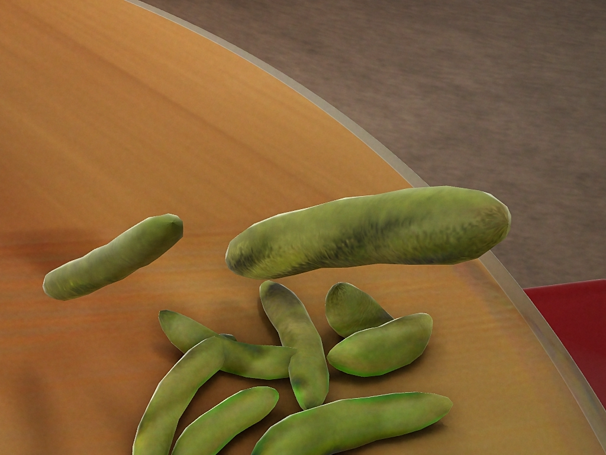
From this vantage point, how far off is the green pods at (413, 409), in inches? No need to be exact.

11 inches.

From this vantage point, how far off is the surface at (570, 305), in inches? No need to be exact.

42 inches.

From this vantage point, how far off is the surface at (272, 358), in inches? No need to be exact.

12 inches.

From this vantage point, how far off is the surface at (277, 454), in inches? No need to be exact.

10 inches.

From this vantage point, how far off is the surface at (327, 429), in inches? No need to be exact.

10 inches.

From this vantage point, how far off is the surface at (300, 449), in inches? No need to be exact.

10 inches.

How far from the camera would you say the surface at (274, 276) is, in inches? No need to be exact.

12 inches.

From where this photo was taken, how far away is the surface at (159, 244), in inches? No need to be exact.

8 inches.

